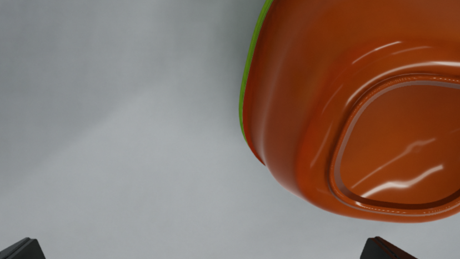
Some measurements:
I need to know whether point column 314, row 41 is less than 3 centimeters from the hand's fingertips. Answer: no
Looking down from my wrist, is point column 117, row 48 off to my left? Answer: yes
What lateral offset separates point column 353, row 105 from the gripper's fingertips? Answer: 4.2 centimeters right
